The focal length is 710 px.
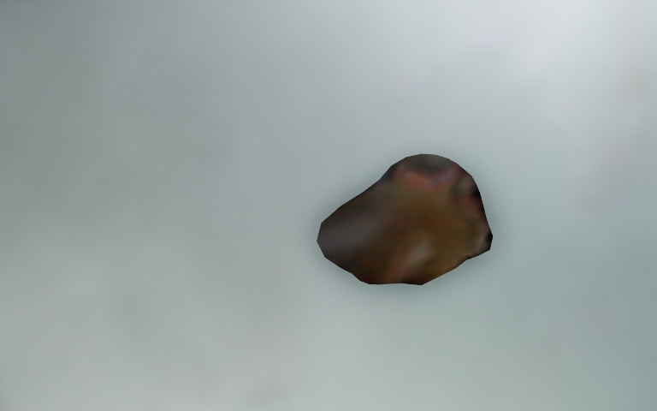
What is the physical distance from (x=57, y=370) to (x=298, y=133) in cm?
8.2

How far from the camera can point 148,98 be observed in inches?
6.58

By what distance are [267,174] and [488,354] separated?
0.067 m

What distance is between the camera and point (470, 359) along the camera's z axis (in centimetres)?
16.8

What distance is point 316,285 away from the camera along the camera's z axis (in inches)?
6.63

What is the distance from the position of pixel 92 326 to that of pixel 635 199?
5.15 inches

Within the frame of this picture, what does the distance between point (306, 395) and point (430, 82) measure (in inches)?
3.12

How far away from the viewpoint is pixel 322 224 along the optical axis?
0.161 m

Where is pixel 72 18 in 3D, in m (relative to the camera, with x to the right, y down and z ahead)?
(-0.060, -0.044, 0.167)

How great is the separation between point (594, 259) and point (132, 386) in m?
0.114

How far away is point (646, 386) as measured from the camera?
0.166 m

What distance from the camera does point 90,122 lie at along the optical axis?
0.552ft

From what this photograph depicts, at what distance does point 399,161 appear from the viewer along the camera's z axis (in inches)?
6.46

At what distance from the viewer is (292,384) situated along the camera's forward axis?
0.559 feet

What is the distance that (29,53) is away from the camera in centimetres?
16.8

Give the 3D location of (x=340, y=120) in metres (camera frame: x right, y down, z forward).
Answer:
(0.003, -0.020, 0.165)

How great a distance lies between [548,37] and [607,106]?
21 mm

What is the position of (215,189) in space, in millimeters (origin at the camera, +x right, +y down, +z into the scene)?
(-27, -4, 168)
